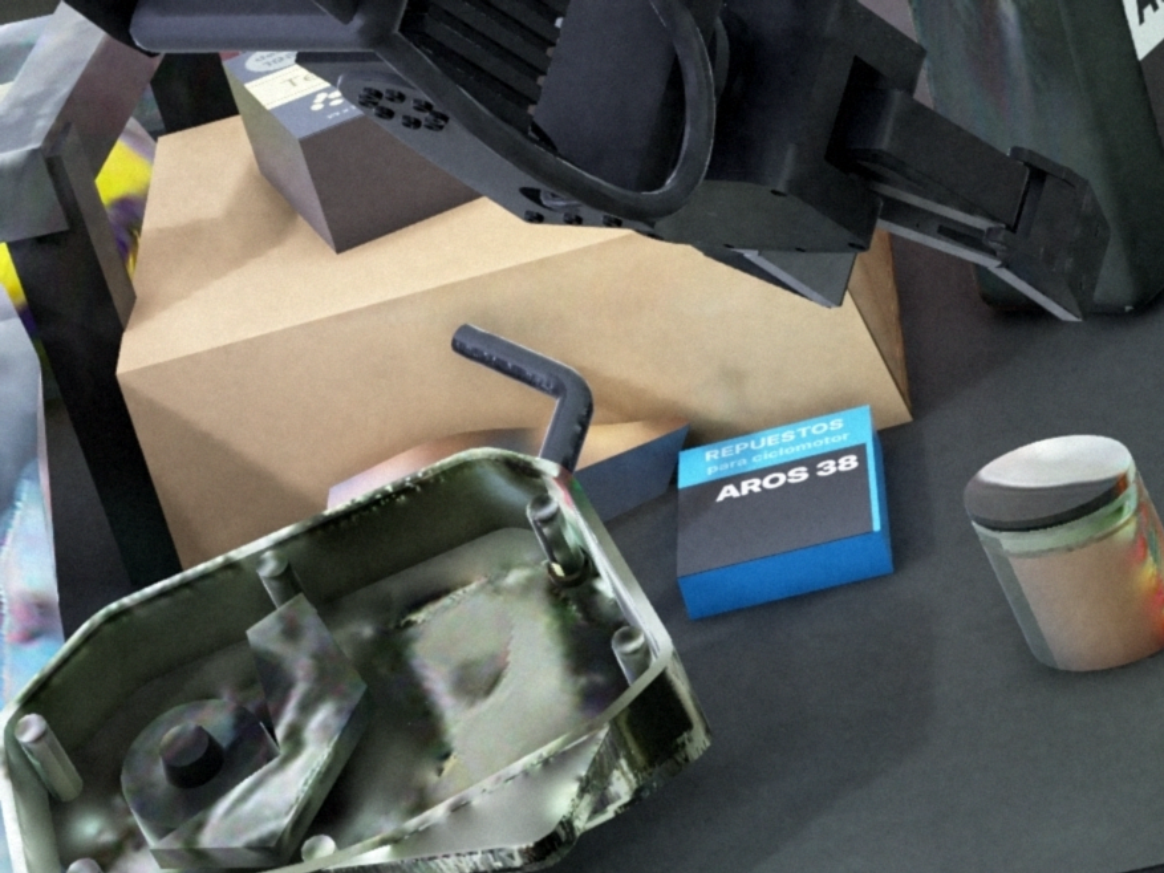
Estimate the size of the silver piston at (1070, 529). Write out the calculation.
Physical span: about 6.6 cm
Endpoints: (1031, 444), (1130, 661)
Span in the image = sqrt((1130 - 1031)^2 + (661 - 444)^2) = 239 px
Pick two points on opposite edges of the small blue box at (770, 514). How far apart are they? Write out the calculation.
Physical span: about 6.3 cm
Endpoints: (678, 536), (885, 487)
Span in the image = sqrt((885 - 678)^2 + (536 - 487)^2) = 213 px
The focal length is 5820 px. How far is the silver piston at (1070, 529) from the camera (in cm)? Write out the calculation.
Distance from the camera = focal length * physical span / span in the image = 5820 * 6.6 / 239 = 160.7 cm
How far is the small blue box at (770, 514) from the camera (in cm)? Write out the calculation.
Distance from the camera = focal length * physical span / span in the image = 5820 * 6.3 / 213 = 172.1 cm
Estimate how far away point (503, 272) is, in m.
1.753
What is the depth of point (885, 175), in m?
1.474
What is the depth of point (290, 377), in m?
1.764
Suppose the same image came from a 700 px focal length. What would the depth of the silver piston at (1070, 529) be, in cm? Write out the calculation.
Distance from the camera = focal length * physical span / span in the image = 700 * 6.6 / 239 = 19.3 cm
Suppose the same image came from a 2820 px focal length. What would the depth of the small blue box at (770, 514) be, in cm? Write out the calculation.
Distance from the camera = focal length * physical span / span in the image = 2820 * 6.3 / 213 = 83.4 cm
